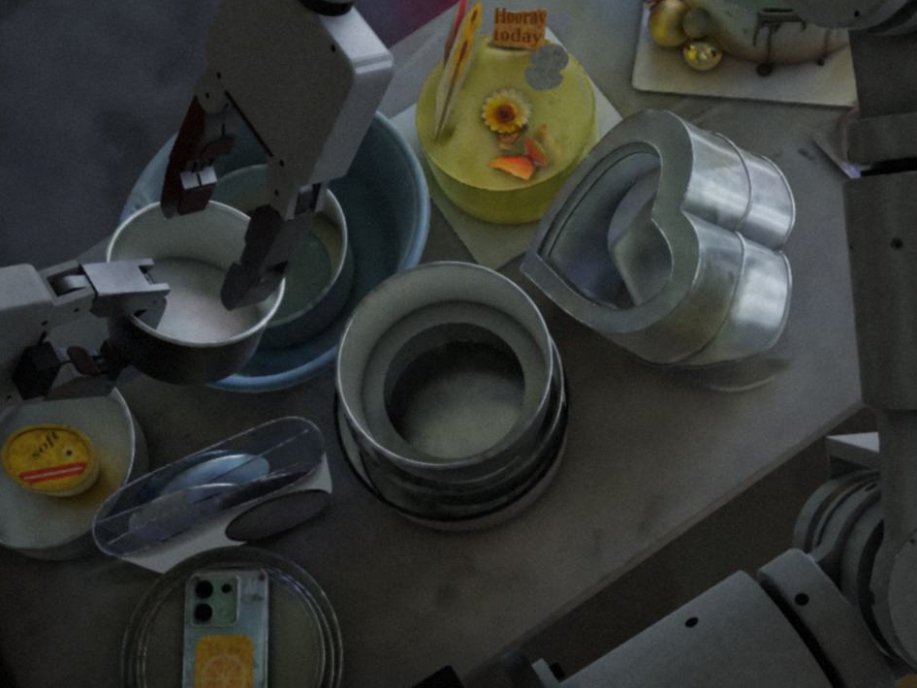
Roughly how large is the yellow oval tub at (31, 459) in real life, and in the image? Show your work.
Actual size ≈ 10.1 cm
Edge pixels: (0, 460), (96, 460)
Apparent size = 96 − 0 = 96 px
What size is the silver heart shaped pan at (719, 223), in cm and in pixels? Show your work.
Actual size ≈ 23.9 cm
Edge pixels: (561, 187), (789, 303)
Apparent size = √((789 − 561)² + (303 − 187)²) = 256 px
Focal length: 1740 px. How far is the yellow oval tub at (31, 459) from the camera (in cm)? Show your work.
Distance = focal length × actual size ÷ apparent size = 1740 × 10.1 ÷ 96 = 183.1 cm
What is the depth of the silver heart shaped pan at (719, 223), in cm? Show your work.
Distance = focal length × actual size ÷ apparent size = 1740 × 23.9 ÷ 256 = 162.4 cm
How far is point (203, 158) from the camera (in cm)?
141.1
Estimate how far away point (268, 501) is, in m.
1.60
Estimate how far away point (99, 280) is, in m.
1.39
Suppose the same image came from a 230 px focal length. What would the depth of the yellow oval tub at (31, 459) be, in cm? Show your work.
Distance = focal length × actual size ÷ apparent size = 230 × 10.1 ÷ 96 = 24.2 cm
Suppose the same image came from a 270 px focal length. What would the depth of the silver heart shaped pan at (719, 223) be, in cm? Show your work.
Distance = focal length × actual size ÷ apparent size = 270 × 23.9 ÷ 256 = 25.2 cm
